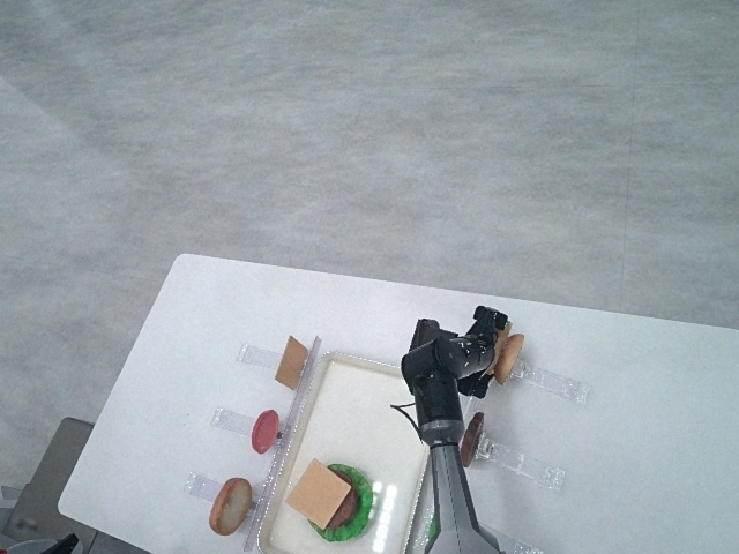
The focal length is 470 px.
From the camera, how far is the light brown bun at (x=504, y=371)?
76.1 centimeters
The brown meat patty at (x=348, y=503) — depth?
76.3 centimeters
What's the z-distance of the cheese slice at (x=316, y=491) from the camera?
78.4 centimeters
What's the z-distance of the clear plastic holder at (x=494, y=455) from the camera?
78.2 centimeters
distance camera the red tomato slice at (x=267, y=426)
85.3 centimeters
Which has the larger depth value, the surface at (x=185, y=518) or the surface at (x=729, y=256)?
The surface at (x=729, y=256)
